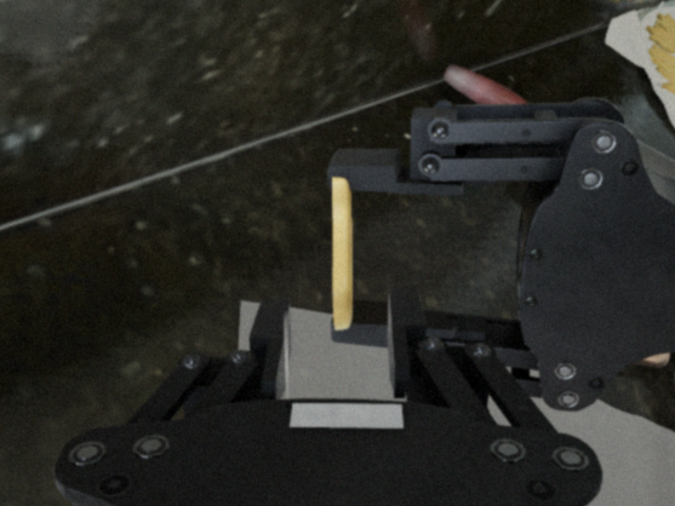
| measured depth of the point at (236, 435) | 132 mm |
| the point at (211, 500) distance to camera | 117 mm |
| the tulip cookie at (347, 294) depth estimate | 213 mm |
